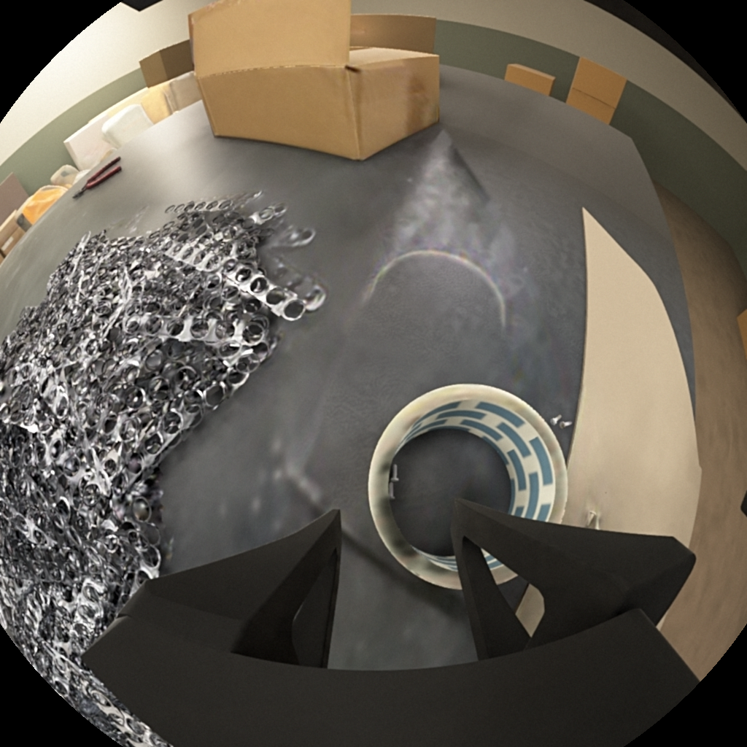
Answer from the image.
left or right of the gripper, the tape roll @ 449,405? right
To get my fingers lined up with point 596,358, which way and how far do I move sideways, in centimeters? 16.8cm to the right
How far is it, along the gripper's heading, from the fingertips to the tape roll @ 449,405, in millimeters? ~47mm
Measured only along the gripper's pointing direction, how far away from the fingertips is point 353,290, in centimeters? ~14.3cm
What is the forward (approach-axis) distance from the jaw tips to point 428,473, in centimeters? ~7.1cm
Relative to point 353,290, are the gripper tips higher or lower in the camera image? lower
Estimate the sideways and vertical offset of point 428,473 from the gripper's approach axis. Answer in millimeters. 24mm to the right and 17mm down
